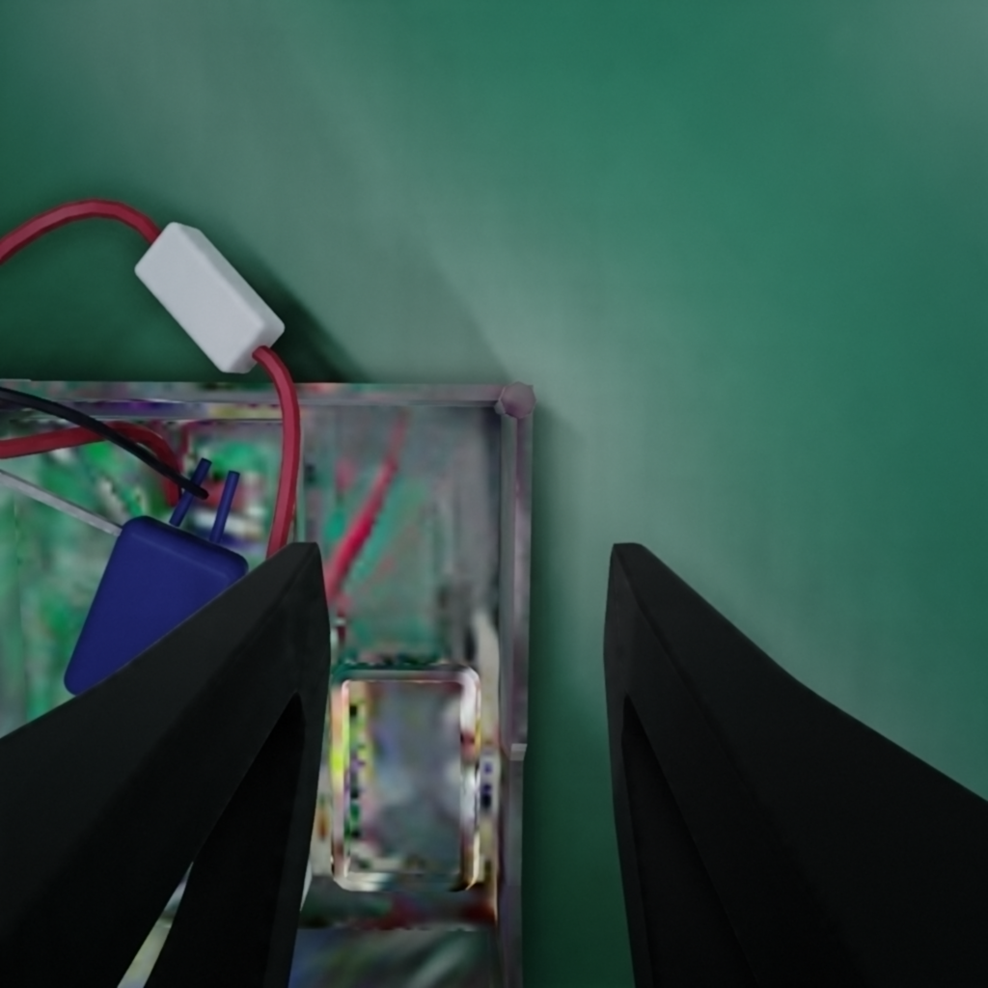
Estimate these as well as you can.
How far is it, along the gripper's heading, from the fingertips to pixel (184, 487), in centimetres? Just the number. 3
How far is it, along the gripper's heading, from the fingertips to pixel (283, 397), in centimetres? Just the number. 3
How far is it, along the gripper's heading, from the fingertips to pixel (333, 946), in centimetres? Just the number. 1
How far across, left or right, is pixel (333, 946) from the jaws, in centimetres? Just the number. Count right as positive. -2
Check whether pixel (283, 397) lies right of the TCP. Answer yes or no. No
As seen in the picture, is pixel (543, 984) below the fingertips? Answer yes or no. Yes
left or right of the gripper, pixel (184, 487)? left
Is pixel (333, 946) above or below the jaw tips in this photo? Below
